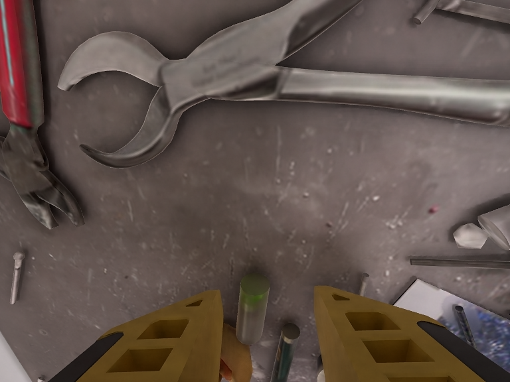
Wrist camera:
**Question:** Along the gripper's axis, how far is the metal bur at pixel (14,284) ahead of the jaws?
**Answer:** Looks like 2.2 cm.

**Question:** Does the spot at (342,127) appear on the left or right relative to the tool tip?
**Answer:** It's right for the spot at (342,127).

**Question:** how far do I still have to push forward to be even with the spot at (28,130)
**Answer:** Approximately 1.3 cm.

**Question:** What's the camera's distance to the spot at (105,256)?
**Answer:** Roughly 10.7 cm.

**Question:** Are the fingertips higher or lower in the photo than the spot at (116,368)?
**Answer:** The fingertips are higher in the photo.

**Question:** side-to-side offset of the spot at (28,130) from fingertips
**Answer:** My estimate is 8.4 cm to the left.

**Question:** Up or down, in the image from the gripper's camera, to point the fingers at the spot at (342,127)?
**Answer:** Up, toward the spot at (342,127).

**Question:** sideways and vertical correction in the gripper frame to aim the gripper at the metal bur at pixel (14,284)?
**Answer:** The sideways and vertical offset from the gripper's axis to the metal bur at pixel (14,284) is 12.6 cm to the left and 1.7 cm down.

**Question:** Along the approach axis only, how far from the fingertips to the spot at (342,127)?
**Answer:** Approx. 0.6 cm.

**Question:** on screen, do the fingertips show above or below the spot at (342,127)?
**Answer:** The fingertips appear below the spot at (342,127) in the image.

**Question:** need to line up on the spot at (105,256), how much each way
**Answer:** Slide 7.3 cm to the left and 0.3 cm up.

